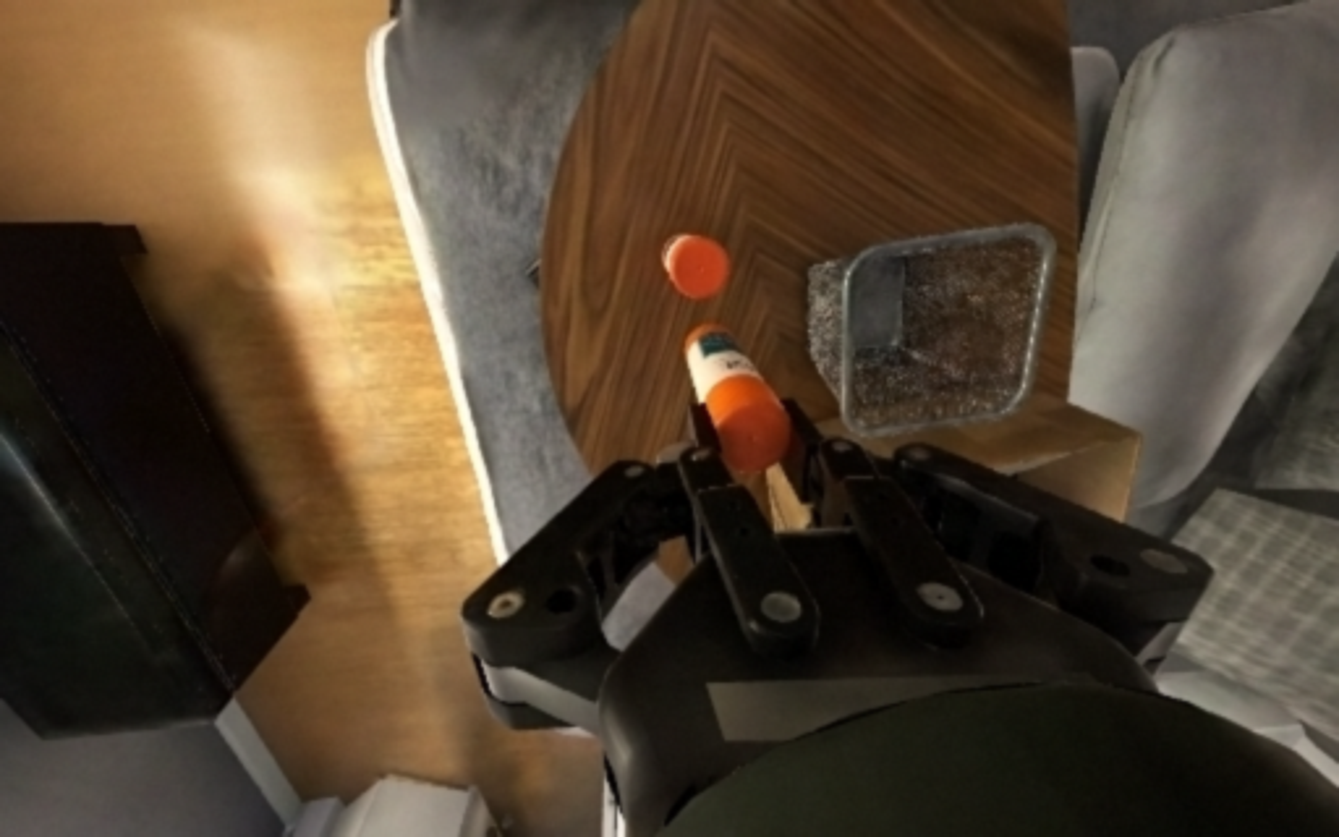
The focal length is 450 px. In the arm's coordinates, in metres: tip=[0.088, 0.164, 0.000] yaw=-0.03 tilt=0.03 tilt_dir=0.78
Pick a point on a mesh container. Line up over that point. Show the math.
Mesh container: pixel (848, 309)
Spot straight below the gripper: (714, 373)
Error right in the picture ~ 0.065 m
Error up in the picture ~ 0.028 m
Picture right, in the arm's axes = (cos(yaw), sin(yaw)) = (cos(-0.03), sin(-0.03)) = (1.000, -0.030)
Picture up, in the arm's axes = (-sin(yaw), cos(yaw)) = (0.030, 1.000)
Move = error right * picture right + error up * picture up = 0.065 * (1.000, -0.030) + 0.028 * (0.030, 1.000) = (0.066, 0.026) m
Target = tip + move = (0.088, 0.164) + (0.066, 0.026) = (0.154, 0.190) m
Length of the move = sqrt(0.066**2 + 0.026**2) = 0.071 m
Already lined up (within 0.02 m)? 0.071 >= 0.02, so no
